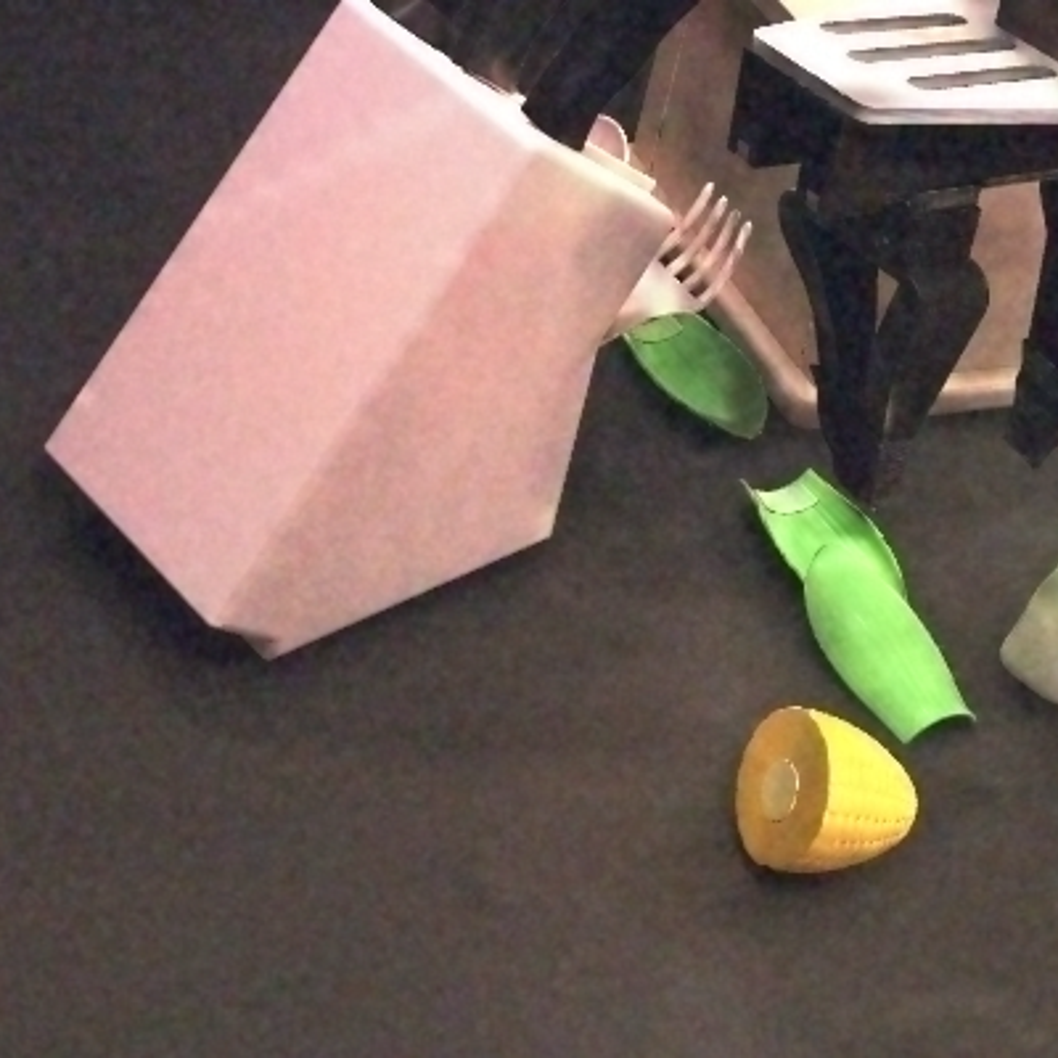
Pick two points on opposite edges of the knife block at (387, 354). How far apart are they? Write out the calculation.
Physical span ~ 13.5 cm
Opposite edges: (208, 624), (537, 130)
Apparent span = sqrt((537 - 208)**2 + (624 - 130)**2) = 594 px
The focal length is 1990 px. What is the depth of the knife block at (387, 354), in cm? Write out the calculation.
Distance from the camera = focal length * physical span / apparent span = 1990 * 13.5 / 594 = 45.2 cm
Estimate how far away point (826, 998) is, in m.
0.448
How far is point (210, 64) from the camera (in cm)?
68.9
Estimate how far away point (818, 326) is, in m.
0.460
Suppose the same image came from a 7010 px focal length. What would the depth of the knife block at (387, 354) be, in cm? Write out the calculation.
Distance from the camera = focal length * physical span / apparent span = 7010 * 13.5 / 594 = 159.3 cm
